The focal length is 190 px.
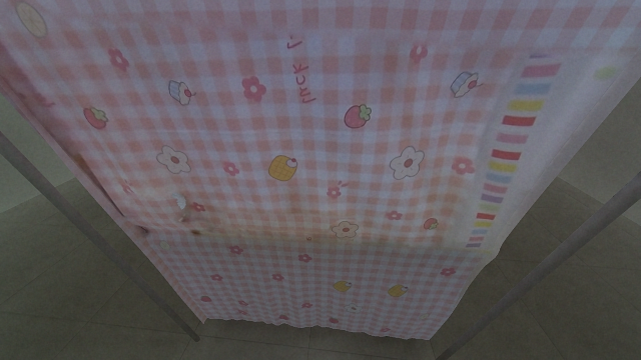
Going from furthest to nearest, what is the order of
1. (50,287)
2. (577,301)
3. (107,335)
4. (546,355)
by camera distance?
(50,287) > (577,301) > (107,335) > (546,355)

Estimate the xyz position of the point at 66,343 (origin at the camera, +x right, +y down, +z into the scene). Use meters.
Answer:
(-1.267, 0.817, 0.962)

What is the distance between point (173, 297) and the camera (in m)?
1.14

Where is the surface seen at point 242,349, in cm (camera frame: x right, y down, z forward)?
(-37.8, 82.7, 94.0)

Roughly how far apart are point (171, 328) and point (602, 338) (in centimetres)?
219.8

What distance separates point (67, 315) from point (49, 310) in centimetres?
13.1

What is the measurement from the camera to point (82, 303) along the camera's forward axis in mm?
1114

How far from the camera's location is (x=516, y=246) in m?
1.42

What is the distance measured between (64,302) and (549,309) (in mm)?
2765

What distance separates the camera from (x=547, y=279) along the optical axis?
1.22 meters

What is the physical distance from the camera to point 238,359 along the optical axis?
0.91m

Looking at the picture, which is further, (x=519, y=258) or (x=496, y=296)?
(x=519, y=258)

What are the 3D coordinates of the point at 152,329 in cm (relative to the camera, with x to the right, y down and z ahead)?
(-87.8, 78.3, 100.9)

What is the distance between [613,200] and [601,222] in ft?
0.14

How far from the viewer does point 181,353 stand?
0.93m

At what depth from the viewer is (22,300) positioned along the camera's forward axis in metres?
1.13

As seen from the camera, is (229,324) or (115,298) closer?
(229,324)

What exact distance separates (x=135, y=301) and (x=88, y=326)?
7.70 inches

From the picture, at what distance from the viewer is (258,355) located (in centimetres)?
92.1

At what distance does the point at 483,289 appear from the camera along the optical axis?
1.17 m

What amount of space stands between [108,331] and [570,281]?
2677 millimetres

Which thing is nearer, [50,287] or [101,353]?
[101,353]

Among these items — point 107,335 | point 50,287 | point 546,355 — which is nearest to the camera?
point 546,355
